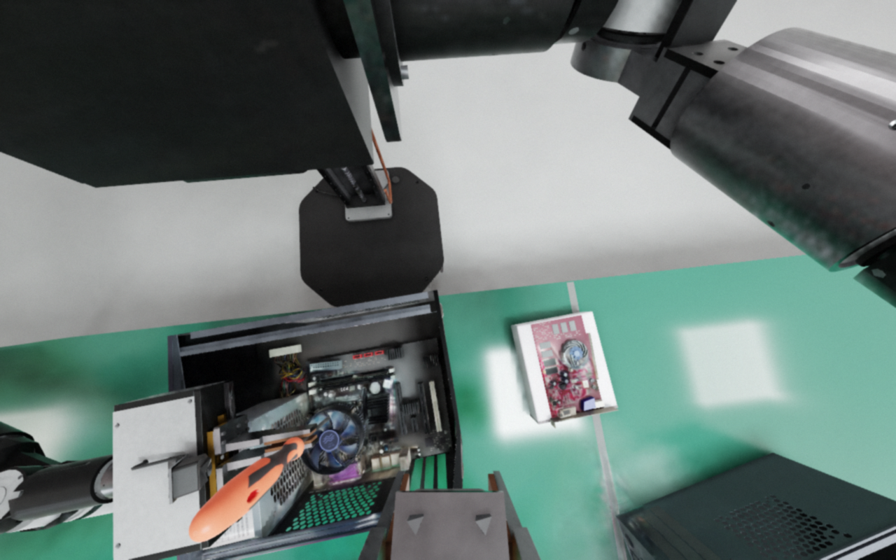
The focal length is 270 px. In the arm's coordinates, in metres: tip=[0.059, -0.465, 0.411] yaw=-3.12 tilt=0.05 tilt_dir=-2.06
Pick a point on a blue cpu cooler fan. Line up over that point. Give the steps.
Blue cpu cooler fan: at (341, 431)
Where the gripper would land: (443, 371)
Error right in the image ≈ -0.165 m
Error up in the image ≈ -0.081 m
Image right, in the arm's axes = (cos(yaw), sin(yaw)) = (cos(-3.12), sin(-3.12)) = (-1.000, -0.022)
Image up, in the arm's axes = (-sin(yaw), cos(yaw)) = (0.022, -1.000)
Move = error right × image right + error up × image up = -0.165 × (-1.000, -0.022) + (-0.081) × (0.022, -1.000) = (0.163, 0.085) m
New position = tip + move = (0.059, -0.465) + (0.163, 0.085) = (0.222, -0.380) m
Length of the move = √(0.163² + 0.085²) = 0.184 m
Lined up to begin with (within 0.02 m)? 0.184 ≥ 0.02, so no
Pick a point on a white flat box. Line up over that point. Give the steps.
White flat box: at (520, 340)
Where the gripper would land: (443, 371)
Error right in the image ≈ 0.138 m
Error up in the image ≈ 0.061 m
Image right, in the arm's axes = (cos(yaw), sin(yaw)) = (cos(-3.12), sin(-3.12)) = (-1.000, -0.022)
Image up, in the arm's axes = (-sin(yaw), cos(yaw)) = (0.022, -1.000)
Move = error right × image right + error up × image up = 0.138 × (-1.000, -0.022) + 0.061 × (0.022, -1.000) = (-0.137, -0.064) m
New position = tip + move = (0.059, -0.465) + (-0.137, -0.064) = (-0.078, -0.529) m
Length of the move = √((-0.137)² + (-0.064)²) = 0.151 m
Lined up to begin with (within 0.02 m)? 0.151 ≥ 0.02, so no
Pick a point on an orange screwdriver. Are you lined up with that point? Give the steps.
Orange screwdriver: at (251, 484)
Where the gripper would land: (443, 371)
Error right in the image ≈ -0.134 m
Error up in the image ≈ -0.016 m
Image right, in the arm's axes = (cos(yaw), sin(yaw)) = (cos(-3.12), sin(-3.12)) = (-1.000, -0.022)
Image up, in the arm's axes = (-sin(yaw), cos(yaw)) = (0.022, -1.000)
Move = error right × image right + error up × image up = -0.134 × (-1.000, -0.022) + (-0.016) × (0.022, -1.000) = (0.134, 0.019) m
New position = tip + move = (0.059, -0.465) + (0.134, 0.019) = (0.193, -0.446) m
Length of the move = √(0.134² + 0.019²) = 0.135 m
Lined up (within 0.02 m)? 0.135 ≥ 0.02, so no
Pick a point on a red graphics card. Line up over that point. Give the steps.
Red graphics card: at (577, 398)
Where the gripper would land: (443, 371)
Error right in the image ≈ 0.235 m
Error up in the image ≈ -0.039 m
Image right, in the arm's axes = (cos(yaw), sin(yaw)) = (cos(-3.12), sin(-3.12)) = (-1.000, -0.022)
Image up, in the arm's axes = (-sin(yaw), cos(yaw)) = (0.022, -1.000)
Move = error right × image right + error up × image up = 0.235 × (-1.000, -0.022) + (-0.039) × (0.022, -1.000) = (-0.236, 0.034) m
New position = tip + move = (0.059, -0.465) + (-0.236, 0.034) = (-0.177, -0.431) m
Length of the move = √((-0.236)² + 0.034²) = 0.238 m
Lined up to begin with (within 0.02 m)? 0.238 ≥ 0.02, so no
